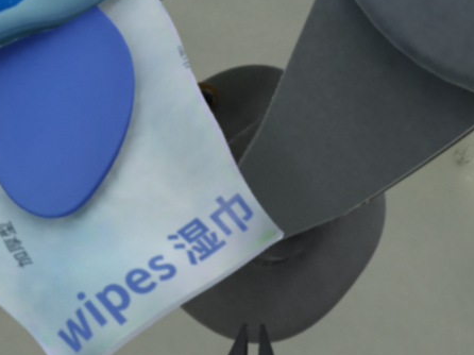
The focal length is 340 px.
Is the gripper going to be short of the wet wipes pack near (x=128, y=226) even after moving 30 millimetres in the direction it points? Nope.
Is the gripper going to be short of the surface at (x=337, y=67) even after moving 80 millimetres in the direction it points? Yep.
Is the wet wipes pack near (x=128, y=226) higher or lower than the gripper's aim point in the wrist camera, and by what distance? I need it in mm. 32 millimetres up.
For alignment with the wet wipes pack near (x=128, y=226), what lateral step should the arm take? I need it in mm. 48 millimetres left.
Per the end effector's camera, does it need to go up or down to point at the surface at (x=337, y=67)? Up.
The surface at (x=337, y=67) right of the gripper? Yep.
